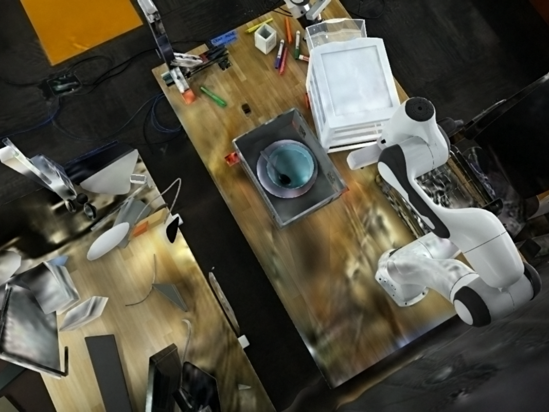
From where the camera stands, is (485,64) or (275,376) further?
(485,64)

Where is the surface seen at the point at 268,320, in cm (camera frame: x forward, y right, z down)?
(238.6, -3.3, 62.2)

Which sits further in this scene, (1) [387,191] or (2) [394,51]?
(2) [394,51]

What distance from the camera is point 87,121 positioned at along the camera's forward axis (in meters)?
2.665

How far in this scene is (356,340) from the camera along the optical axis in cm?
163.7

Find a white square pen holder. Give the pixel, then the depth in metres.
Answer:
(269, 38), 1.841 metres

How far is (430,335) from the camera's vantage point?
1.828m

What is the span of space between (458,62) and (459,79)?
11.8 cm

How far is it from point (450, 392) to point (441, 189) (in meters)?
0.863

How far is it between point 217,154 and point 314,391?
4.045 feet

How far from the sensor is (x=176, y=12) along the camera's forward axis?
2.853m

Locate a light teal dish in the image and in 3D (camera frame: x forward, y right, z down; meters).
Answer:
[291,165], at (1.794, 0.073, -0.168)

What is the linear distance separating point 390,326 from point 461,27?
2174mm

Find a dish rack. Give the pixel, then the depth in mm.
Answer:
[461, 160], 1709 mm

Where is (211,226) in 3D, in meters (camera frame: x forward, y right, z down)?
(2.511, -0.361, 0.119)

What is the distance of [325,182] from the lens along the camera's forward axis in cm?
178.3

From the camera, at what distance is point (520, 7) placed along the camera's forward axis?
2.882m

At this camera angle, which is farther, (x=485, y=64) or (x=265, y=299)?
(x=485, y=64)

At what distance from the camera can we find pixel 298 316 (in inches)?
65.23

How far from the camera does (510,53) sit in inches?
110.11
